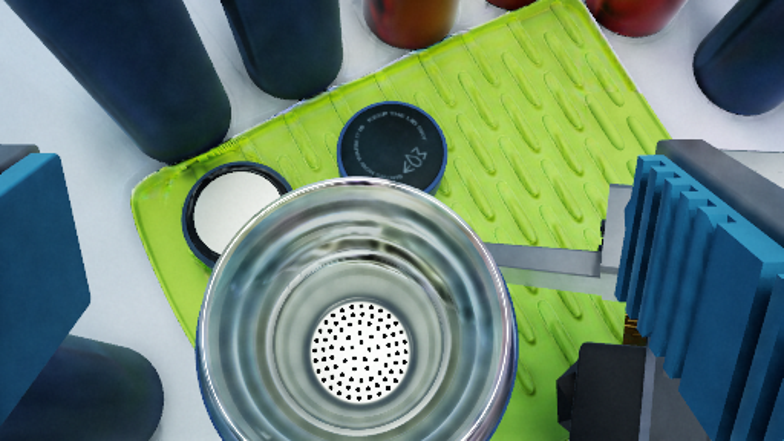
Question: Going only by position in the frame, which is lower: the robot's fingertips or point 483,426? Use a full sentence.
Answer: Point 483,426 is lower in the frame.

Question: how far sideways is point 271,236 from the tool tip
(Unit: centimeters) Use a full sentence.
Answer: Taken left-right from the claw, point 271,236 is located 1.6 centimeters to the left.

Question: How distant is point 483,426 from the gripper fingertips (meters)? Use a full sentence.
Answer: The straight-line distance between the gripper tips and point 483,426 is 0.058 meters.

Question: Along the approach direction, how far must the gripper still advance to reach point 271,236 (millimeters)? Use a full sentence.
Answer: Depth-wise, along the approach, point 271,236 lies in front of the fingers by 33 millimeters.

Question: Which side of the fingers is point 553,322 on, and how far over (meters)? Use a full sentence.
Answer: The TCP must translate sideways to align with point 553,322, by 0.105 meters to the right.

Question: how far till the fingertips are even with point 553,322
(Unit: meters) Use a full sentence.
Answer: The remaining forward travel before the fingers are even with point 553,322 is 0.232 meters.

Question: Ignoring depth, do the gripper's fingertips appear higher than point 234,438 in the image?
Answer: Yes.

